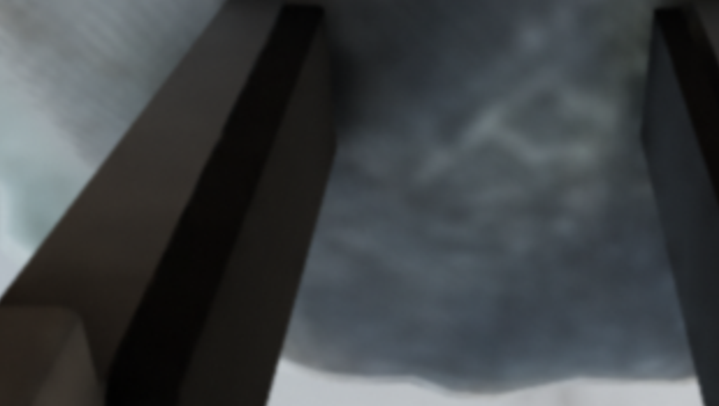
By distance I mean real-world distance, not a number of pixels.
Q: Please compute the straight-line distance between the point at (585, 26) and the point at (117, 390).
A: 1.8 in
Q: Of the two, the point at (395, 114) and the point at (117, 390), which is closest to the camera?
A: the point at (117, 390)
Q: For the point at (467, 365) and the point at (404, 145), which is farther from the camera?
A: the point at (467, 365)
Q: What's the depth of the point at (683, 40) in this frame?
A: 2.7 in
